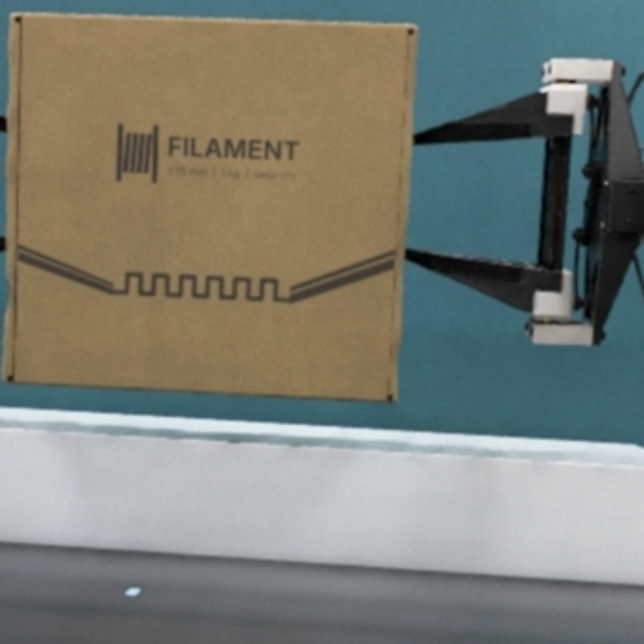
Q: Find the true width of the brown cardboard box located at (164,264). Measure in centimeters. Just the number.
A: 21.4
